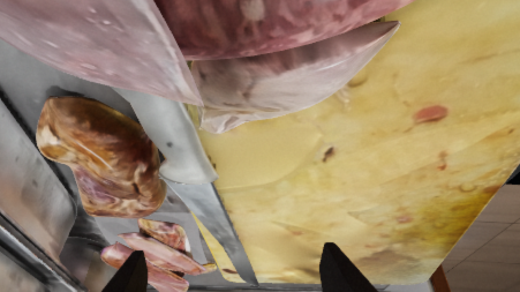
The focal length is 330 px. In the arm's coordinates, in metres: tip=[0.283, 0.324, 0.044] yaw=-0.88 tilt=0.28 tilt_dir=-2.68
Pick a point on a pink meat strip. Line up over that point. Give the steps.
Pink meat strip: at (155, 256)
Going straight down, the gripper lands at: (243, 67)
Offset right in the image ≈ -0.099 m
Offset up in the image ≈ -0.299 m
Image right, in the arm's axes = (cos(yaw), sin(yaw)) = (cos(-0.88), sin(-0.88)) = (0.637, -0.771)
Image up, in the arm's axes = (-sin(yaw), cos(yaw)) = (0.771, 0.637)
Move = offset right * image right + offset up * image up = -0.099 * (0.637, -0.771) + (-0.299) * (0.771, 0.637) = (-0.294, -0.114) m
Target = tip + move = (0.283, 0.324) + (-0.294, -0.114) = (-0.011, 0.210) m
Length of the move = sqrt((-0.294)^2 + (-0.114)^2) = 0.315 m
Lined up already (within 0.02 m)? 0.315 >= 0.02, so no
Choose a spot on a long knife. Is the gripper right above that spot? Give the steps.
Long knife: at (178, 137)
Going straight down, the gripper lands at: (243, 67)
Offset right in the image ≈ -0.045 m
Offset up in the image ≈ -0.070 m
Image right, in the arm's axes = (cos(yaw), sin(yaw)) = (cos(-0.88), sin(-0.88)) = (0.637, -0.771)
Image up, in the arm's axes = (-sin(yaw), cos(yaw)) = (0.771, 0.637)
Move = offset right * image right + offset up * image up = -0.045 * (0.637, -0.771) + (-0.070) * (0.771, 0.637) = (-0.083, -0.010) m
Target = tip + move = (0.283, 0.324) + (-0.083, -0.010) = (0.200, 0.314) m
Length of the move = sqrt((-0.083)^2 + (-0.010)^2) = 0.084 m
Lined up (within 0.02 m)? 0.084 >= 0.02, so no
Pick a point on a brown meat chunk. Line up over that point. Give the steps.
Brown meat chunk: at (113, 163)
Going straight down, the gripper lands at: (243, 67)
Offset right in the image ≈ -0.098 m
Offset up in the image ≈ -0.099 m
Image right, in the arm's axes = (cos(yaw), sin(yaw)) = (cos(-0.88), sin(-0.88)) = (0.637, -0.771)
Image up, in the arm's axes = (-sin(yaw), cos(yaw)) = (0.771, 0.637)
Move = offset right * image right + offset up * image up = -0.098 * (0.637, -0.771) + (-0.099) * (0.771, 0.637) = (-0.139, 0.012) m
Target = tip + move = (0.283, 0.324) + (-0.139, 0.012) = (0.144, 0.336) m
Length of the move = sqrt((-0.139)^2 + 0.012^2) = 0.140 m
Lined up already (within 0.02 m)? 0.140 >= 0.02, so no
